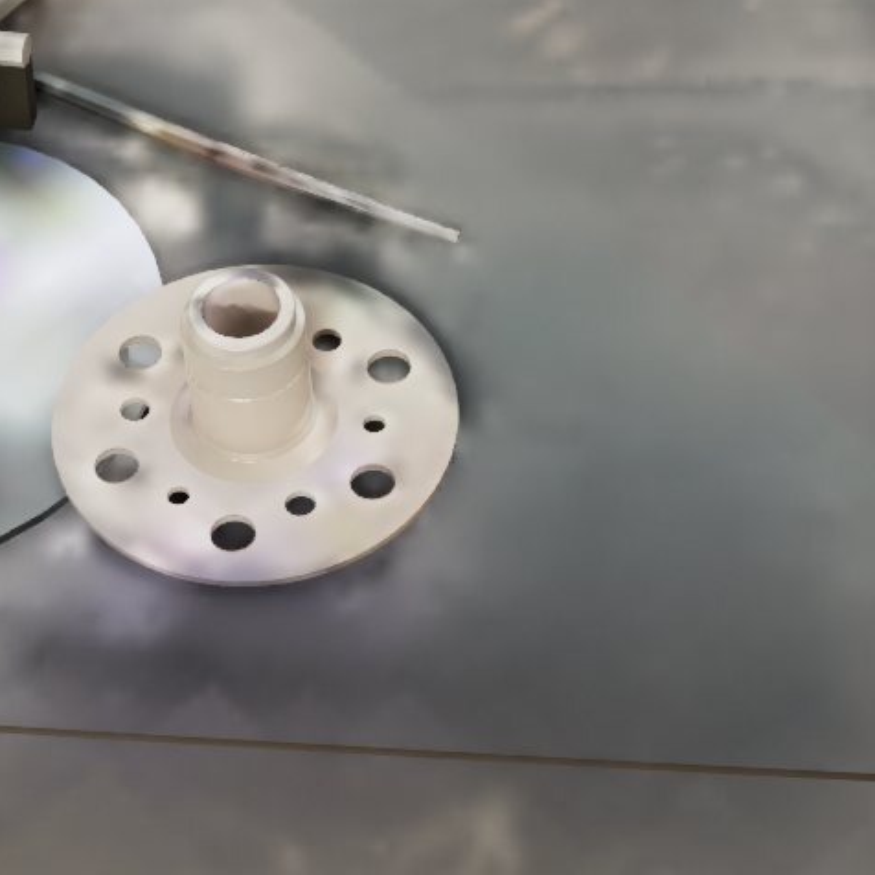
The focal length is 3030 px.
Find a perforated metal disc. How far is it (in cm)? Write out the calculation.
Pixel: (234, 440)
Opposite edges: (51, 425), (457, 425)
Size in the image = 457 − 51 = 406 px
True size ≈ 10.1 cm
Depth = focal length × true size / size in the image = 3030 × 10.1 / 406 = 75.4 cm
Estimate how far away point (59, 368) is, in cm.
77.1
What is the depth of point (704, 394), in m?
0.743
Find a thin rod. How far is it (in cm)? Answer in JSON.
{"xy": [190, 144], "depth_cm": 81.3}
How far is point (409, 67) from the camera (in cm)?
82.8
